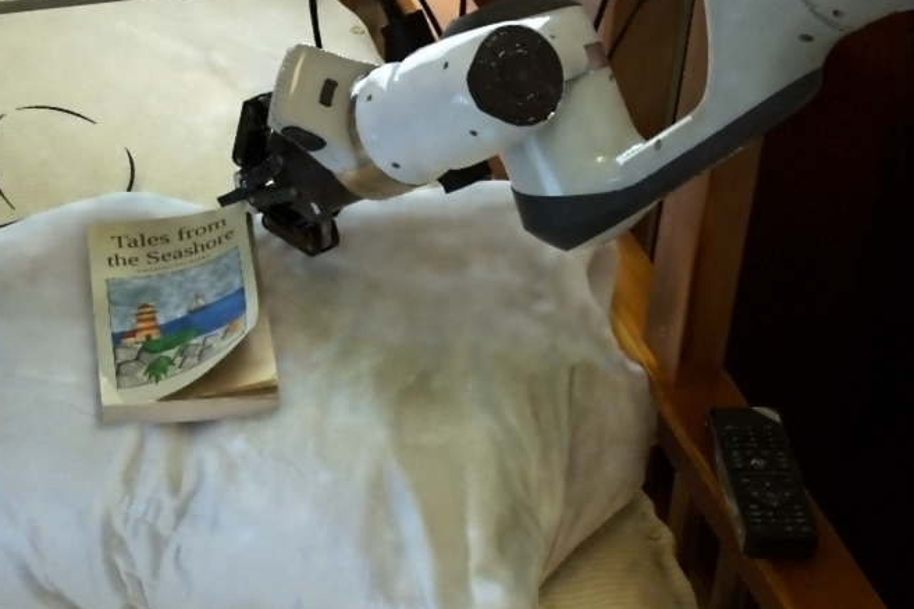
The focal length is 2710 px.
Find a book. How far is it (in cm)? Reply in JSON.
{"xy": [189, 292], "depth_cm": 197.5}
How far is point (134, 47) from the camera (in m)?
2.673
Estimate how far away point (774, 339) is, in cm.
309.1
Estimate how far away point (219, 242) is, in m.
2.008
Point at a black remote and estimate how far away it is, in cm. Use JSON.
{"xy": [782, 502], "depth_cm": 193.4}
